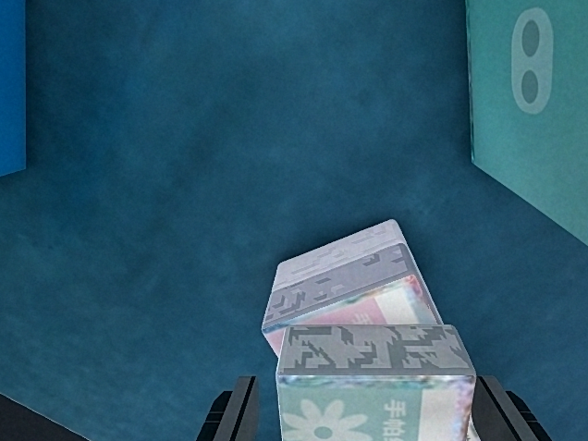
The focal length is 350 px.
Seen from the camera, the point at <587, 224> lies at a depth of 8 centimetres.
From the viewpoint of this photo, the point at <520, 7> is 10 centimetres away.
Of the point at <373, 388> and the point at <368, 247>, the one nearer the lens is the point at <373, 388>.
The point at <531, 179> and the point at <279, 282> differ in depth, and the closer of them is the point at <531, 179>.
From the viewpoint of this photo, the point at <532, 430> is 11 centimetres away.
As the crow flies, the point at <368, 247> to the point at <587, 224> is 9 centimetres.
The real-world distance between the point at <520, 7> and the point at <373, 388> is approximately 13 centimetres.
